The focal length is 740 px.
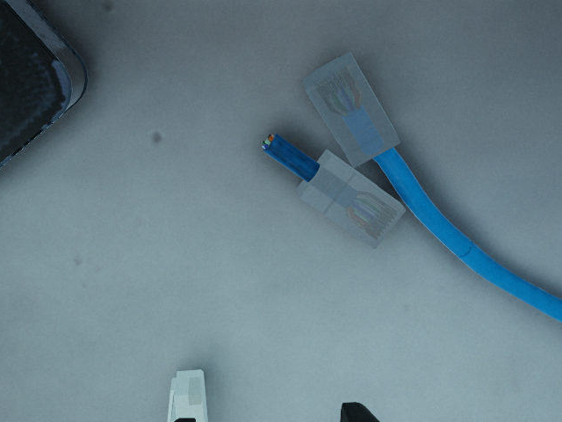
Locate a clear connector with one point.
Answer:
(353,98)

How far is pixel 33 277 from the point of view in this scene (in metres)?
0.17

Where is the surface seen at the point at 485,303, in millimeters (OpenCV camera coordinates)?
(51, 23, 185)

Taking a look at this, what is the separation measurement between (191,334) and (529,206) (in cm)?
8.8

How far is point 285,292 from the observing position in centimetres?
18.1

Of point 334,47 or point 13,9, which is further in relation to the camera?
point 334,47

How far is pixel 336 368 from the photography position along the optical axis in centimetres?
18.8

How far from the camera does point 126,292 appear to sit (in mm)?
177

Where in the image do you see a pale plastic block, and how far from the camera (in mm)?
(183,394), 174 mm

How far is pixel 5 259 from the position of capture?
173mm

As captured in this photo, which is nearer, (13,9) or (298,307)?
(13,9)

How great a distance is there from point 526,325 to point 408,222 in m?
0.04

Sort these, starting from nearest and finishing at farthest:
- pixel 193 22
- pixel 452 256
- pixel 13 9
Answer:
pixel 13 9, pixel 193 22, pixel 452 256

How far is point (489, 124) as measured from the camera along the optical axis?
17.2 centimetres

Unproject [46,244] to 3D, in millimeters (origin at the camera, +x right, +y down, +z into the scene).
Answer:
(-55, 8, 173)

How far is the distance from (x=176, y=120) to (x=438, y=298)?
7.8 cm

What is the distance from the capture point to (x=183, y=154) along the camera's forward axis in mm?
169

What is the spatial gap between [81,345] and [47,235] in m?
0.03

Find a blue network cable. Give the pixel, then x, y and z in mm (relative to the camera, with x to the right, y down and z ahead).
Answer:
(421, 205), at (32, -1, 169)

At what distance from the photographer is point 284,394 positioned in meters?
0.19
